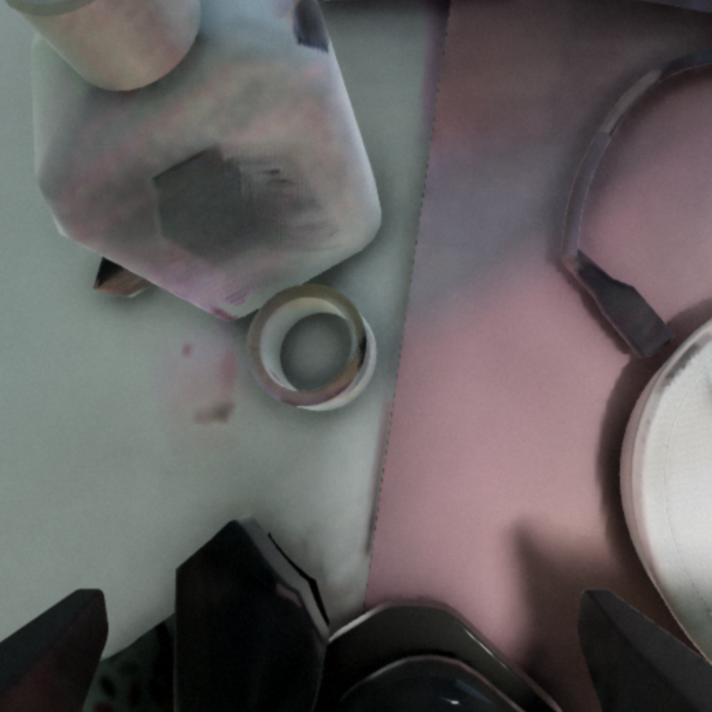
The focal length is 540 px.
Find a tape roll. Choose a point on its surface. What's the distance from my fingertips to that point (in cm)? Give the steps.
Where the fingertips would meet: at (342, 613), depth: about 9.6 cm
Tape roll: at (317, 339), depth: about 16.9 cm
Forward = object depth - fingertip depth = 16.9 - 9.6 = 7.3 cm
Right of the fingertips: about -0.9 cm
Down from the fingertips: about -4.7 cm
Straight-line distance = sqrt(forward^2 + right^2 + down^2) = sqrt(7.3^2 + (-0.9)^2 + (-4.7)^2) = 8.7 cm
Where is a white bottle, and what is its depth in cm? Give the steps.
Position in the image: (225, 128)
Edge pixels: (45, 201), (349, 99)
Size in the image = sqrt((349 - 45)^2 + (201 - 99)^2) = 321 px
Actual size: about 6.2 cm
Depth = focal length * actual size / size in the image = 540 * 6.2 / 321 = 10.4 cm
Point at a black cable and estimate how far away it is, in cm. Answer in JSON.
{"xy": [649, 325], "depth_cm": 13.5}
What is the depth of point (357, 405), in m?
0.16
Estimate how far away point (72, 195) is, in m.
0.10
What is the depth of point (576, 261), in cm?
14.2
